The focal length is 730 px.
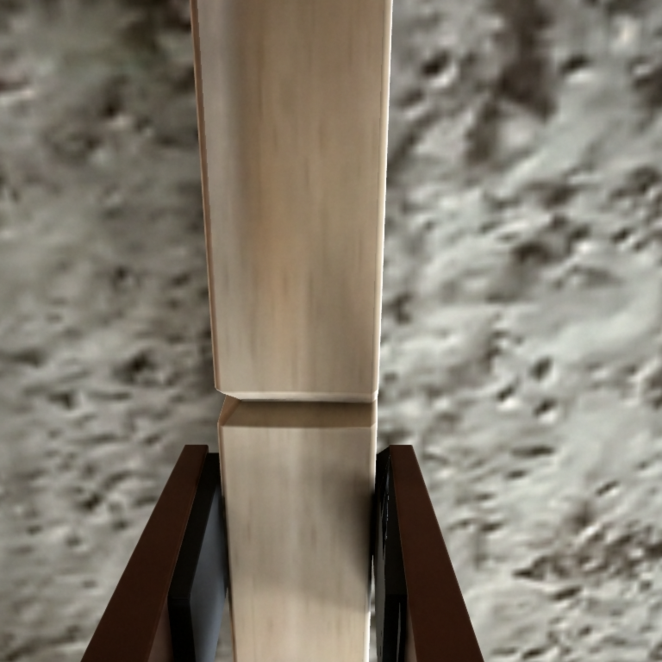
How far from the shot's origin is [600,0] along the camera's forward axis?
0.150 metres

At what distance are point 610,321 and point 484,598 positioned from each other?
8.7cm

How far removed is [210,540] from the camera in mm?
116

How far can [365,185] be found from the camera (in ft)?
0.323

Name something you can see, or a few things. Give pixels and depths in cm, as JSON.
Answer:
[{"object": "pale wooden grooved rod", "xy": [277, 196], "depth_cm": 9.9}]

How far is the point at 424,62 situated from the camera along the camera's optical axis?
15.3 cm

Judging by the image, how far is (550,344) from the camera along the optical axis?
178 millimetres

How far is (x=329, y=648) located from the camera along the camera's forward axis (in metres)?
0.133

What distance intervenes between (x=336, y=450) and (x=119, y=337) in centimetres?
7.8

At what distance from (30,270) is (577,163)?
12.5 centimetres

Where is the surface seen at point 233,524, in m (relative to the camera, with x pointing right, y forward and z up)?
(-0.016, 0.122, -0.032)

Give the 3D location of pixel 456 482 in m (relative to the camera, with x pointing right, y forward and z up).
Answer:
(0.033, 0.192, -0.040)

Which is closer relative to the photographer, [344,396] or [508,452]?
[344,396]

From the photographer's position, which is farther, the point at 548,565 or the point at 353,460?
the point at 548,565

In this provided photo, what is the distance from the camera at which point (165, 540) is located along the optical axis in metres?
0.107

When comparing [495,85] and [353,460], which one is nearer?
[353,460]

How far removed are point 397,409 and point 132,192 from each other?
0.267 ft

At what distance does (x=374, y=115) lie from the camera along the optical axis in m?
0.095
